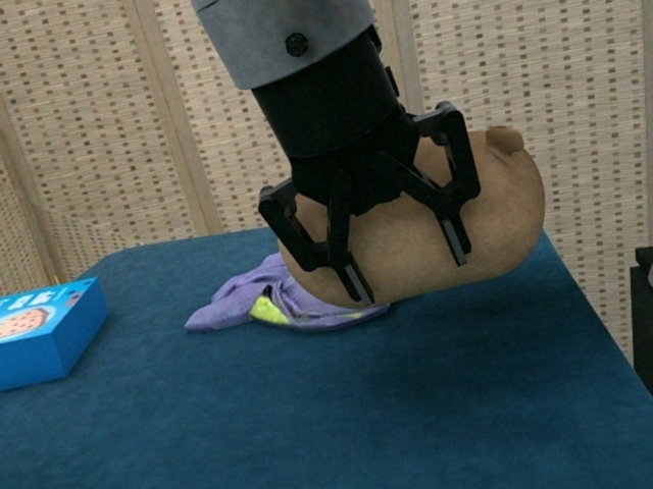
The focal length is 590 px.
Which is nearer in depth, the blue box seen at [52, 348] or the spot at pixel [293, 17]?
The spot at pixel [293, 17].
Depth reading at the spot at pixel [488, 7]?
1193 millimetres.
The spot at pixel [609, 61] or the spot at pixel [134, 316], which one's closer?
The spot at pixel [134, 316].
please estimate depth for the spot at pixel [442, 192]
383 millimetres.
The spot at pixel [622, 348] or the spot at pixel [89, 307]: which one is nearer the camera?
The spot at pixel [89, 307].
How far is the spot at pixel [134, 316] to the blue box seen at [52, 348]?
144 millimetres.
